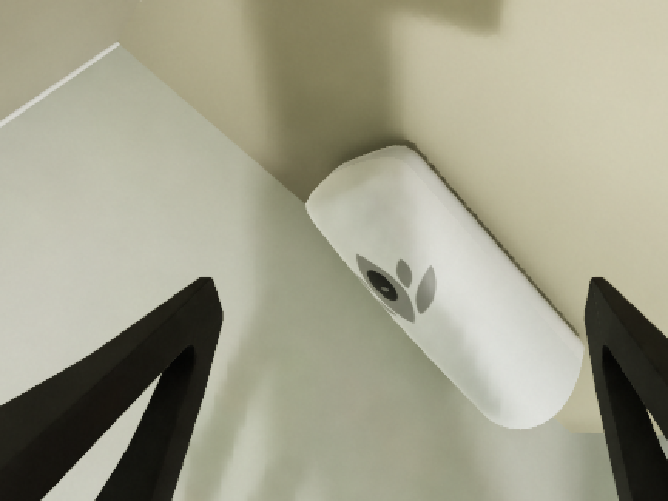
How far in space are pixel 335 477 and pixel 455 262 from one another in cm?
16.2

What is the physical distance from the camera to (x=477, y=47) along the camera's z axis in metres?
0.22

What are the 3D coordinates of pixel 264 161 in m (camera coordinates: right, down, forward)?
(-0.042, -0.066, 0.381)

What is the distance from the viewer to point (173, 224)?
0.35 meters

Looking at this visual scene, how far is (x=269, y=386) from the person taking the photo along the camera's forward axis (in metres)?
0.37

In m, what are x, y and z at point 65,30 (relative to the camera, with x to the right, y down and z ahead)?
(-0.121, -0.107, 0.266)

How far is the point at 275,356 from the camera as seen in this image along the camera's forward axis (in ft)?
1.22

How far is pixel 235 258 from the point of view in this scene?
0.37m

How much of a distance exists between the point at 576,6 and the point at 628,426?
149 millimetres

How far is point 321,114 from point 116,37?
0.457ft

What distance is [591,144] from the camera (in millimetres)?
229

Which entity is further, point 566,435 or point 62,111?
point 566,435

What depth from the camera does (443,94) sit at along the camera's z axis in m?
0.25

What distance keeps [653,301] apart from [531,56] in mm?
175

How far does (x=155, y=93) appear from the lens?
36.1 cm
